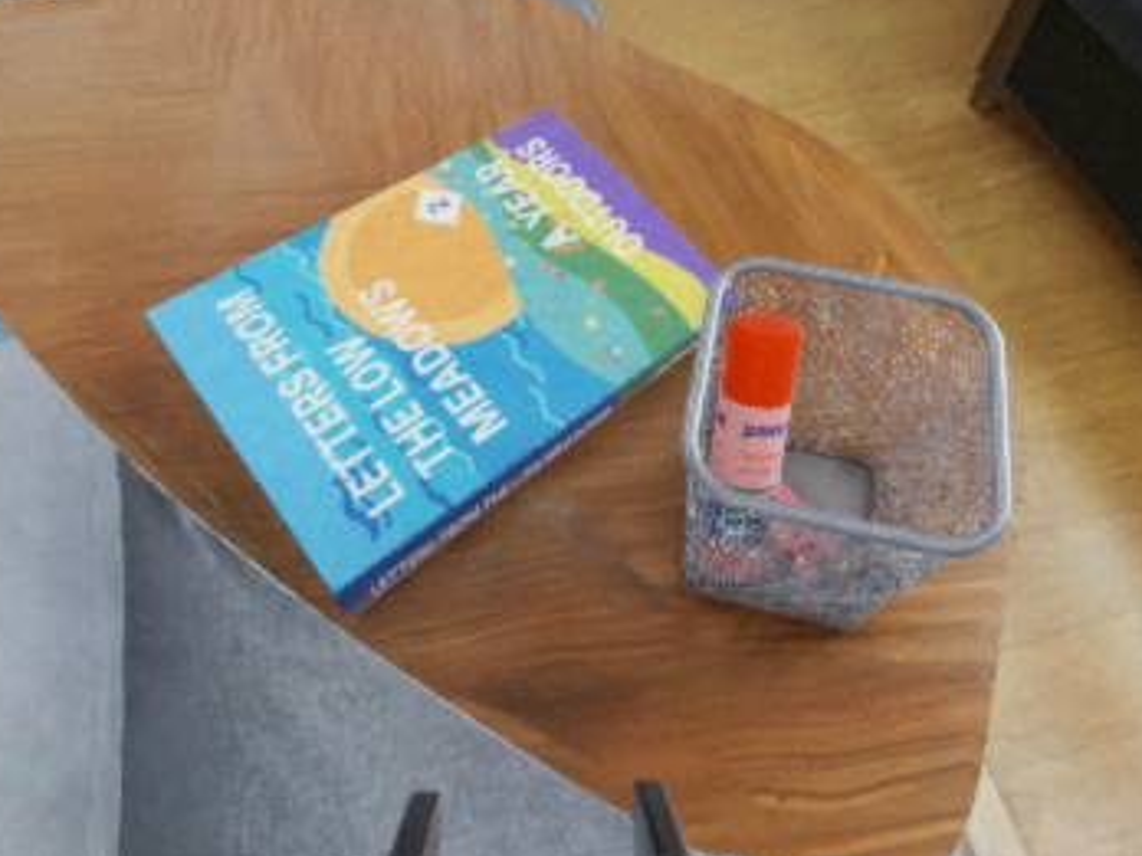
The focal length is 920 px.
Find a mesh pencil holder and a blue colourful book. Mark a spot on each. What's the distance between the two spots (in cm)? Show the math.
Mesh pencil holder: at (845, 601), depth ≈ 35.1 cm
Blue colourful book: at (487, 349), depth ≈ 41.6 cm
Difference across the image ≈ 16.7 cm
Depth difference = 41.6 - 35.1 = 6.5 cm
Straight-line distance = √(difference across the image² + depth difference²) = √(16.7² + 6.5²) = 17.9 cm
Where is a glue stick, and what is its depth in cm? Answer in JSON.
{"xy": [736, 441], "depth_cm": 35.3}
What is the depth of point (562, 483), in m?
0.423
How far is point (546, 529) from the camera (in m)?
0.411
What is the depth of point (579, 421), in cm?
40.4
